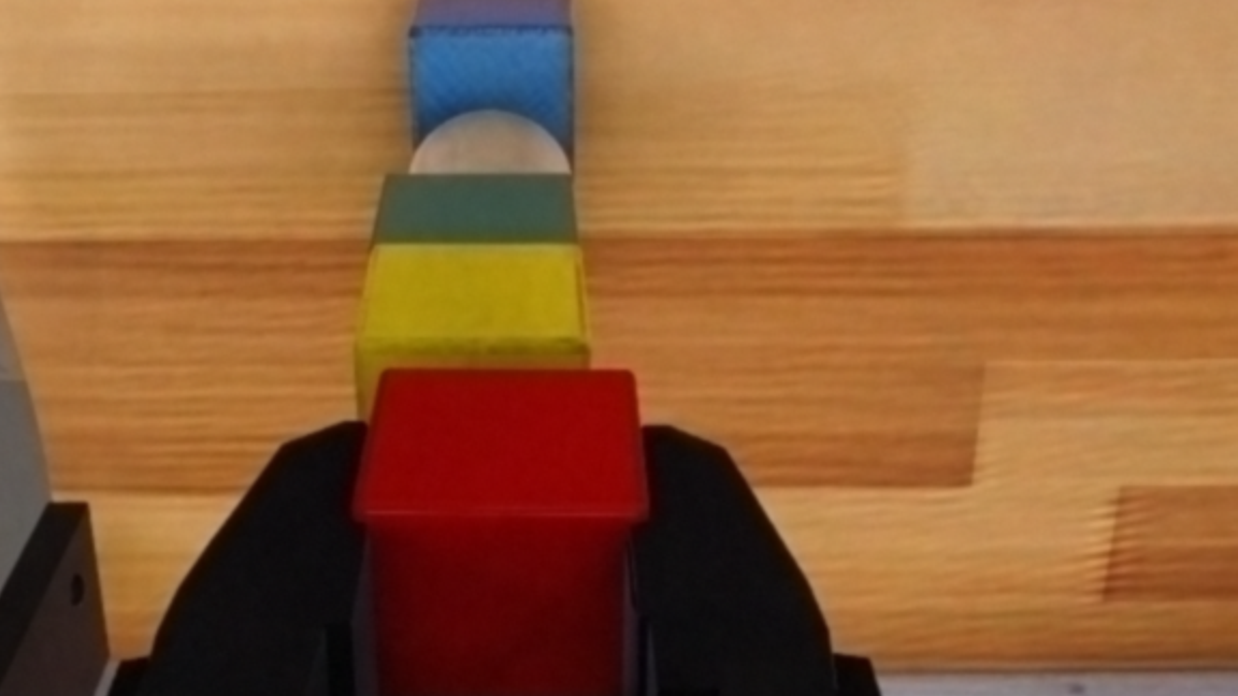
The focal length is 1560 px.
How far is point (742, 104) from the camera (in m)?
0.301
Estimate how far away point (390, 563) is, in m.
0.158
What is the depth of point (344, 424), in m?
0.175
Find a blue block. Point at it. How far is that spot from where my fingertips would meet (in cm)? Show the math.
Where the fingertips would meet: at (505, 510), depth ≈ 18.0 cm
Blue block: at (456, 35), depth ≈ 26.5 cm
Ahead = object depth - fingertip depth = 26.5 - 18.0 = 8.5 cm
Right of the fingertips ≈ -1.1 cm
Down from the fingertips ≈ -6.4 cm
Total distance = sqrt(ahead^2 + right^2 + down^2) = sqrt(8.5^2 + (-1.1)^2 + (-6.4)^2) = 10.7 cm
